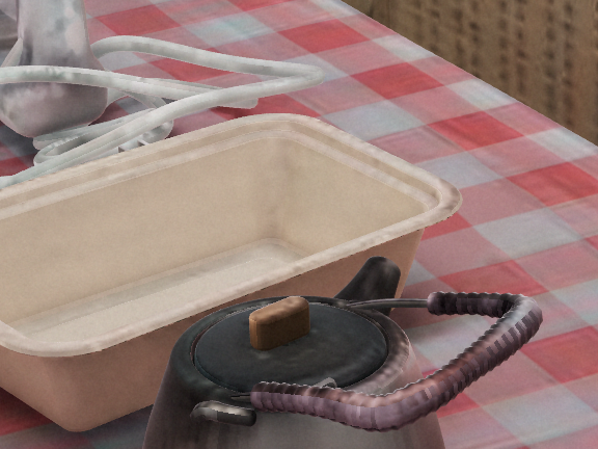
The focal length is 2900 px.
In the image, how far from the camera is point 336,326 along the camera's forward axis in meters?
0.911

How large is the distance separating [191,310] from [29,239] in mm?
109

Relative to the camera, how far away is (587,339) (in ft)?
3.383

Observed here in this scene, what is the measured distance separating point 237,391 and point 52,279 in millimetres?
188

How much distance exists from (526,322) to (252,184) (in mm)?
239

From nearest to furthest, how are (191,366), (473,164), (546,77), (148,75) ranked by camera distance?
1. (191,366)
2. (473,164)
3. (148,75)
4. (546,77)

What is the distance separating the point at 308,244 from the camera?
3.565 feet

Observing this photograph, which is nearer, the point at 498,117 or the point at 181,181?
the point at 181,181

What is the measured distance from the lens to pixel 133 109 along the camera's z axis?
4.041ft

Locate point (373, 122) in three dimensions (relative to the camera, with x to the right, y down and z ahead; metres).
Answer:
(0.031, -0.043, 1.210)

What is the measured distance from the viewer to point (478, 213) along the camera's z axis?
112.7cm

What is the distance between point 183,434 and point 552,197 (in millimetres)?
293

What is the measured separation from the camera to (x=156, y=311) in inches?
41.45

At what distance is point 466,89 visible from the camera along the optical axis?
123.6 centimetres

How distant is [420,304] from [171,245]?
0.615 ft

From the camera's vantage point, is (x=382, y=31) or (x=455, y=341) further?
(x=382, y=31)

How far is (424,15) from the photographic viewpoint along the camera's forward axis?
6.388 ft

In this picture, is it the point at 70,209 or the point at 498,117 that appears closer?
the point at 70,209

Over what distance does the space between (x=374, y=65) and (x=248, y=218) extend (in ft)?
0.619

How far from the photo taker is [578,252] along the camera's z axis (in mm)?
1094

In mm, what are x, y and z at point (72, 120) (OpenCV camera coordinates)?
(-93, -43, 1185)

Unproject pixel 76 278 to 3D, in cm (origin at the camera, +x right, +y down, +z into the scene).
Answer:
(-8.1, 1.9, 105.9)

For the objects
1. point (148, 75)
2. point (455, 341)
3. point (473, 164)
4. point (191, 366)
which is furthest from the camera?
point (148, 75)
